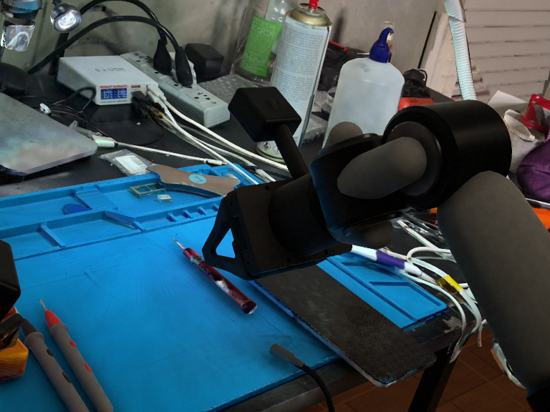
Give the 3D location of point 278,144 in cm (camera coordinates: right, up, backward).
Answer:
(0.2, 4.6, -65.7)

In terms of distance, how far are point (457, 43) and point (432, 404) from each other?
30.60 inches

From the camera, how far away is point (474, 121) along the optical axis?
52.2 cm

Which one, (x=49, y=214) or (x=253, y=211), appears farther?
(x=49, y=214)

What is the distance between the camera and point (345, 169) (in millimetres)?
544

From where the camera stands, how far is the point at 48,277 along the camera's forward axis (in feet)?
2.230

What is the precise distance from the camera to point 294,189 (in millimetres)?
629

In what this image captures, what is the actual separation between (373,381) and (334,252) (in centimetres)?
10.3

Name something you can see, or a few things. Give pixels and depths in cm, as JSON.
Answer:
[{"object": "red-tipped multimeter probe", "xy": [76, 364], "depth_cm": 58.3}, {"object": "black-tipped multimeter probe", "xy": [40, 347], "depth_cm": 58.7}, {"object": "white usb charging station", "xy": [124, 94], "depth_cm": 98.5}, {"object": "phone", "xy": [359, 343], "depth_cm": 69.1}, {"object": "microscope", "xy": [21, 154], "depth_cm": 81.7}]

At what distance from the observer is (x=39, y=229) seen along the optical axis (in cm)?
73.6

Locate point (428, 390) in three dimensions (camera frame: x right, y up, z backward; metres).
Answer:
(0.244, -0.293, -1.380)

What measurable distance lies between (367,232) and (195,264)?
22.7 cm

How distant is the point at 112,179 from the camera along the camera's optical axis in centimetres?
83.4

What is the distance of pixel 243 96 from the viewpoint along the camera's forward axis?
0.660 m

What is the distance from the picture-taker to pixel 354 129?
567mm

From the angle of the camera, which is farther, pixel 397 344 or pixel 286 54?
pixel 286 54

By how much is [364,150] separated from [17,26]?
41.1 cm

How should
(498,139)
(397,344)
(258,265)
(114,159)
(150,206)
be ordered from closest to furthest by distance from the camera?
(498,139)
(258,265)
(397,344)
(150,206)
(114,159)
